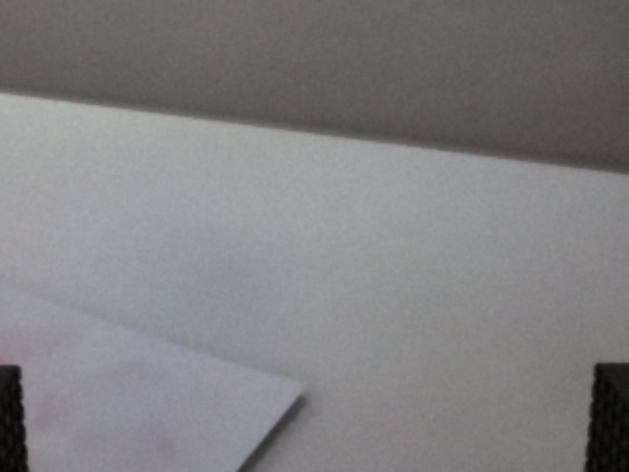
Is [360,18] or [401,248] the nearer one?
[401,248]

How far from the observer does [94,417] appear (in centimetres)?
26.6

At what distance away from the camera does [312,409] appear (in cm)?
27.8

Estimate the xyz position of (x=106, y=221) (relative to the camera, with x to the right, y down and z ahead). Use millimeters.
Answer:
(-80, -6, 371)

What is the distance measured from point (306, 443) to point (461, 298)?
0.09m

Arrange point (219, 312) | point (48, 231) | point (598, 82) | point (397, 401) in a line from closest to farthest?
point (397, 401) < point (219, 312) < point (48, 231) < point (598, 82)

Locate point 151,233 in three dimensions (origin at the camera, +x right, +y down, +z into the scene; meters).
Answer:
(-0.061, -0.001, 0.364)

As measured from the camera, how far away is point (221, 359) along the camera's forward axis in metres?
0.29

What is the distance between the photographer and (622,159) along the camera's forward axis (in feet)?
1.44

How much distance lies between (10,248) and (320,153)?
0.15 meters

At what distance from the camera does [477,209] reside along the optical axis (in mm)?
396

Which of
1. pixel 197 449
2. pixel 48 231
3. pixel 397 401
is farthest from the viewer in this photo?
pixel 48 231

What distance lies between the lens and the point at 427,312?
12.83 inches

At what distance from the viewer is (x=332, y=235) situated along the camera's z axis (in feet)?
1.22

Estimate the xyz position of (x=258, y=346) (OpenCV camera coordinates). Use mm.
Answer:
(-17, 34, 304)

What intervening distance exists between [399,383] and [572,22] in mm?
204

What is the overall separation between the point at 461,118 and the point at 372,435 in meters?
0.22

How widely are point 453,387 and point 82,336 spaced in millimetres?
114

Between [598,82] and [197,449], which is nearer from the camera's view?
[197,449]

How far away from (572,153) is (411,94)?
0.08m

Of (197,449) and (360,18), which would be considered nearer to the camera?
(197,449)

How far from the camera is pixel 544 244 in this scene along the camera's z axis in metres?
0.37

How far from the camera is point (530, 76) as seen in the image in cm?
43.2
